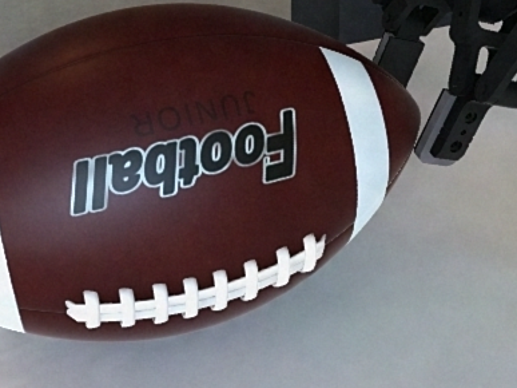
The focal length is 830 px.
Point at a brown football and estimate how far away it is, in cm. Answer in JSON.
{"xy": [83, 206], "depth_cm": 30.5}
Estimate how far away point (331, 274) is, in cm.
42.5
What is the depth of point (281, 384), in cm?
36.7
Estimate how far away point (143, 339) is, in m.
0.350
